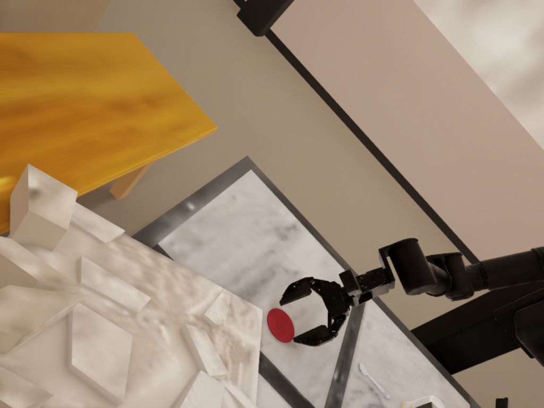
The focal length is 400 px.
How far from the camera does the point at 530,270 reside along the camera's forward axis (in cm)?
106.3

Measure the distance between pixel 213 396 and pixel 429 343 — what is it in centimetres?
106.9

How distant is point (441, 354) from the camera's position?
1.47m

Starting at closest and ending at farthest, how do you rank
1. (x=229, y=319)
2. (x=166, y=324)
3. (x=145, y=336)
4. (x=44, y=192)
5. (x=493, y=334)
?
(x=44, y=192) → (x=145, y=336) → (x=166, y=324) → (x=229, y=319) → (x=493, y=334)

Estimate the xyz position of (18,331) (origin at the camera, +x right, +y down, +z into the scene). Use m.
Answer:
(-0.325, 0.163, 0.509)

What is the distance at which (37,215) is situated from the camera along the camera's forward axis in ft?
2.04

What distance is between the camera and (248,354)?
2.815ft

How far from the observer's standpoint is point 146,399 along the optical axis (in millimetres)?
635

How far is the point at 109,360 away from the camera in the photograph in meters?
0.61

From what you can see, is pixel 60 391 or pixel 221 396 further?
pixel 221 396

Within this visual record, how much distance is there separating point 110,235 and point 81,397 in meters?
0.30

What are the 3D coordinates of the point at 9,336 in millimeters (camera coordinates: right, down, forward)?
(-334, 168, 506)

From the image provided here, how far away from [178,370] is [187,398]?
0.07 metres

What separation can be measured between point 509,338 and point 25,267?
1.45 meters

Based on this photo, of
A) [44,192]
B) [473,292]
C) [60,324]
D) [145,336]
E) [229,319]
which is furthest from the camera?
[473,292]

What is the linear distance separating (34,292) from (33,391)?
0.13 meters

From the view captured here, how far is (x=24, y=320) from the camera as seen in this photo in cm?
52.1

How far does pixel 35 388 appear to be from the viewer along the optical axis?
0.49 metres

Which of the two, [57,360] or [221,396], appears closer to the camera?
[57,360]

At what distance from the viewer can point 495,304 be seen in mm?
1396

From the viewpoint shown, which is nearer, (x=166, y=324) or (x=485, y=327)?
(x=166, y=324)

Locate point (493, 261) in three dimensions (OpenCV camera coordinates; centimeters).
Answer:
(62.1, 16.0, 111.1)

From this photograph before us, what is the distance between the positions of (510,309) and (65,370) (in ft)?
4.24
